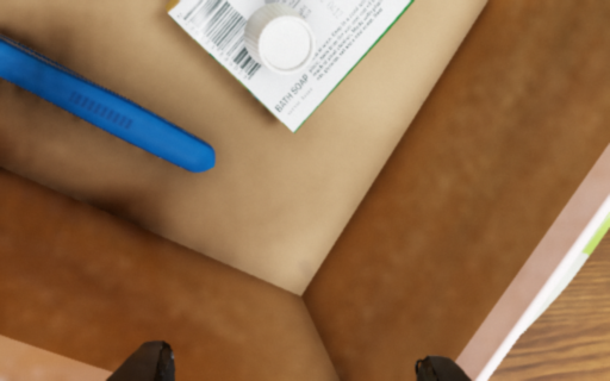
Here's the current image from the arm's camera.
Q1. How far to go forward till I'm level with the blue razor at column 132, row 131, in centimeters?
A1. 13 centimeters ahead.

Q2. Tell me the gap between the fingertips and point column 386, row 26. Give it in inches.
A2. Around 6 inches, I'd say.

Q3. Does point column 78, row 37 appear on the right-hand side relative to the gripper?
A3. no

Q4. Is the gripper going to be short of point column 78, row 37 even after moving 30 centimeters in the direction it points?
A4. no

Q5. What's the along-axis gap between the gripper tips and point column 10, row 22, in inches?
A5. Close to 5 inches.

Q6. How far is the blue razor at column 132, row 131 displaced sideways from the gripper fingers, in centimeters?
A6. From here, 5 centimeters to the left.

